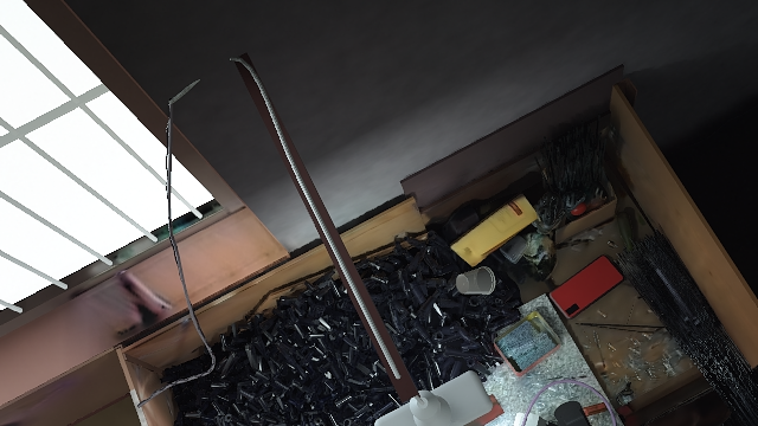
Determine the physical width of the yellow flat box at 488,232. It's about 0.08 m across.
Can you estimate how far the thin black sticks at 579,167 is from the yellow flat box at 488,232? Best guess: 0.25 m.
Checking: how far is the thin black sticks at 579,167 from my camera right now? Depth: 1.89 m.
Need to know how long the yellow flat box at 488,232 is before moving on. Around 0.20 m, longest side.
